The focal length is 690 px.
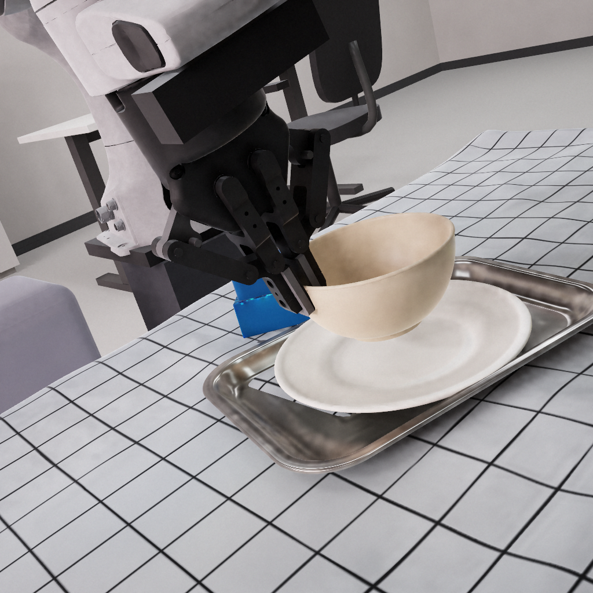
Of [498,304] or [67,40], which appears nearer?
[67,40]

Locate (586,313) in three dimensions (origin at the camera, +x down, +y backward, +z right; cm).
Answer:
(1.1, -46.4, 19.5)

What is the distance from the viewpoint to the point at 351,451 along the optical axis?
1.332 feet

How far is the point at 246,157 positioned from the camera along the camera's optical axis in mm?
387

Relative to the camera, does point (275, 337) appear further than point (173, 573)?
Yes

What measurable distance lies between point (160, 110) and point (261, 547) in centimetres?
22.1

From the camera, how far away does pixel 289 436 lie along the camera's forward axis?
439 millimetres

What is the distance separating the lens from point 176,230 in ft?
1.244

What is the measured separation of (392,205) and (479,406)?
466mm

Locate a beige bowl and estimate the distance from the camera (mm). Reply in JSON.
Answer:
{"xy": [365, 257], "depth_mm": 516}

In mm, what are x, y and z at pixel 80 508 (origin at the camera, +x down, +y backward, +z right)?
(133, -434, -136)

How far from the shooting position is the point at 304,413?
18.06 inches

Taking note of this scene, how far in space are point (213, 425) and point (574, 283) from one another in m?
0.275

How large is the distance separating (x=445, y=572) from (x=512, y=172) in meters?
0.628

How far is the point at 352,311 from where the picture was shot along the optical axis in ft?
1.378

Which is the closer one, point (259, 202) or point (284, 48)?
point (284, 48)

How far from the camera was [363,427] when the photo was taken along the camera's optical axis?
42.5cm

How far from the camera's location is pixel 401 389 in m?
0.436
